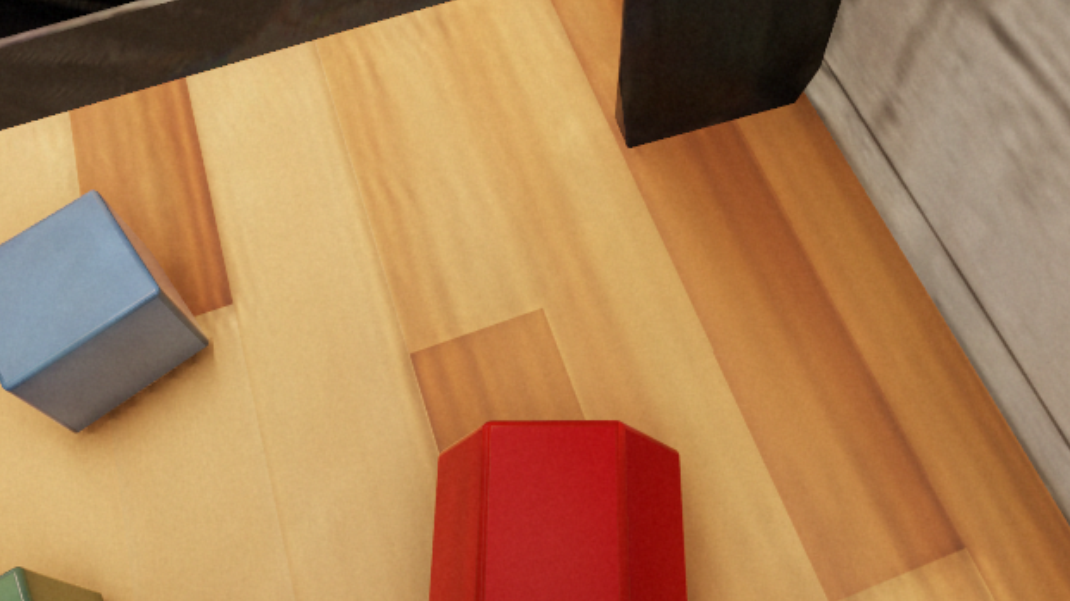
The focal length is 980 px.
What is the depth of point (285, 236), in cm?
21.6
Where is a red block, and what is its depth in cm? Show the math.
Pixel: (524, 524)
Endpoints: (431, 564), (685, 564)
Size in pixels = 685 - 431 = 254 px
Actual size ≈ 4.2 cm
Depth = focal length × actual size / size in pixels = 980 × 4.2 / 254 = 16.2 cm
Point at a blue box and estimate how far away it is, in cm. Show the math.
Pixel: (50, 297)
Endpoints: (20, 232), (129, 398)
Size in pixels = √((129 - 20)² + (398 - 232)²) = 199 px
Actual size ≈ 3.8 cm
Depth = focal length × actual size / size in pixels = 980 × 3.8 / 199 = 18.7 cm
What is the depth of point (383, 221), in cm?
21.7
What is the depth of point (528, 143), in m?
0.226
